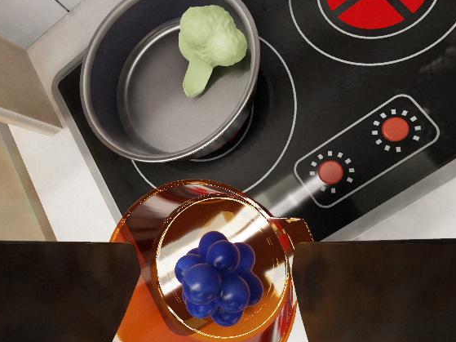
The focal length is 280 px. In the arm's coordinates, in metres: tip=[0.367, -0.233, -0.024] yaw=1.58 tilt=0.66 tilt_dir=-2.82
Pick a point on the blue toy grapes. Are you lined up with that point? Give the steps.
Blue toy grapes: at (226, 268)
Going straight down, the gripper lands at: (254, 237)
Error right in the image ≈ -0.009 m
Error up in the image ≈ -0.012 m
Image right, in the arm's axes = (cos(yaw), sin(yaw)) = (cos(1.58), sin(1.58)) = (-0.009, 1.000)
Image up, in the arm's axes = (-sin(yaw), cos(yaw)) = (-1.000, -0.009)
Move = error right · image right + error up · image up = -0.009 · (-0.009, 1.000) + (-0.012) · (-1.000, -0.009) = (0.012, -0.009) m
Target = tip + move = (0.367, -0.233) + (0.012, -0.009) = (0.379, -0.242) m
Length of the move = √(0.012² + (-0.009)²) = 0.015 m
Lined up (within 0.02 m)? 0.015 < 0.02, so yes
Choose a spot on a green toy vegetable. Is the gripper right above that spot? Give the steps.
Green toy vegetable: at (202, 40)
Going straight down, the gripper lands at: (254, 237)
Error right in the image ≈ -0.019 m
Error up in the image ≈ 0.096 m
Image right, in the arm's axes = (cos(yaw), sin(yaw)) = (cos(1.58), sin(1.58)) = (-0.009, 1.000)
Image up, in the arm's axes = (-sin(yaw), cos(yaw)) = (-1.000, -0.009)
Move = error right · image right + error up · image up = -0.019 · (-0.009, 1.000) + 0.096 · (-1.000, -0.009) = (-0.096, -0.020) m
Target = tip + move = (0.367, -0.233) + (-0.096, -0.020) = (0.271, -0.253) m
Length of the move = √((-0.096)² + (-0.020)²) = 0.098 m
Lined up (within 0.02 m)? 0.098 ≥ 0.02, so no
